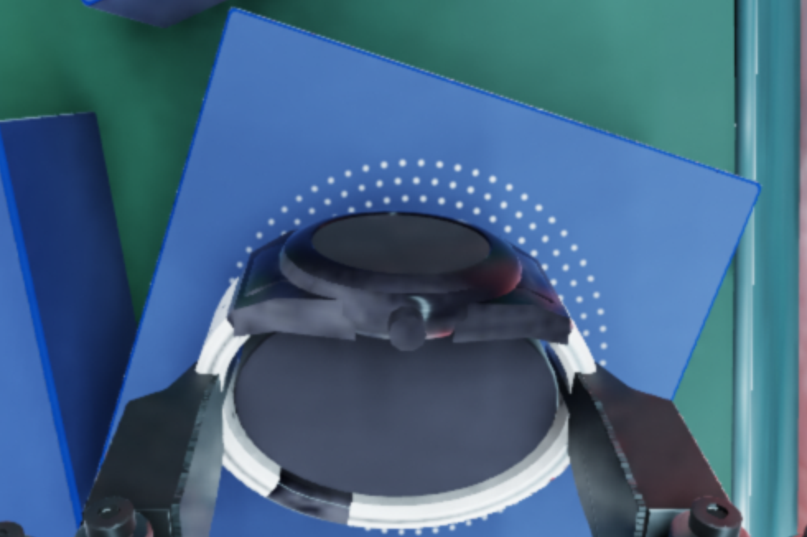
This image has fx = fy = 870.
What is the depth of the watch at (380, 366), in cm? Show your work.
Physical span ~ 6.9 cm
Edge pixels: (212, 319), (568, 419)
Span in the image = sqrt((568 - 212)**2 + (419 - 319)**2) = 370 px
Depth = focal length * physical span / span in the image = 870 * 6.9 / 370 = 16.2 cm
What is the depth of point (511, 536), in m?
0.212
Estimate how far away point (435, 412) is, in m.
0.156
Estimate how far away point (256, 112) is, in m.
0.192
